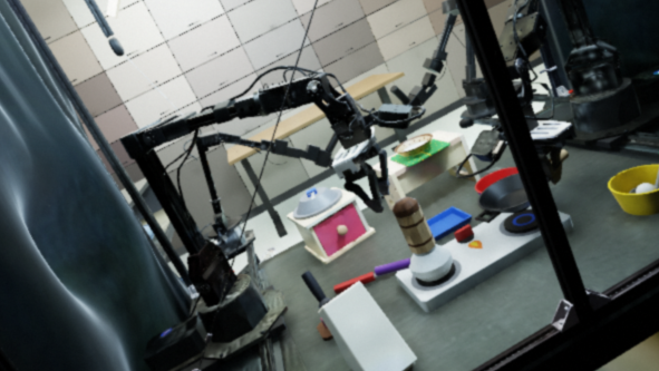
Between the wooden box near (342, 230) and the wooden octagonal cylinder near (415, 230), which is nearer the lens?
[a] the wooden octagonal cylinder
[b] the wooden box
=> [a]
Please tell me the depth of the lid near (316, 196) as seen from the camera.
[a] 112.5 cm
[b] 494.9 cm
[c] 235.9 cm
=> [a]
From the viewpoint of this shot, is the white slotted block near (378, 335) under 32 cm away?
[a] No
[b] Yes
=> [a]
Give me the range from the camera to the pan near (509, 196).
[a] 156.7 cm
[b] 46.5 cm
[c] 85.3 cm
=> [c]
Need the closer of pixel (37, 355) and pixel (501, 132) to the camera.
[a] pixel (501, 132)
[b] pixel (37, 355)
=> [b]
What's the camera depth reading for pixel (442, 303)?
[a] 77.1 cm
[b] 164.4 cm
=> [a]
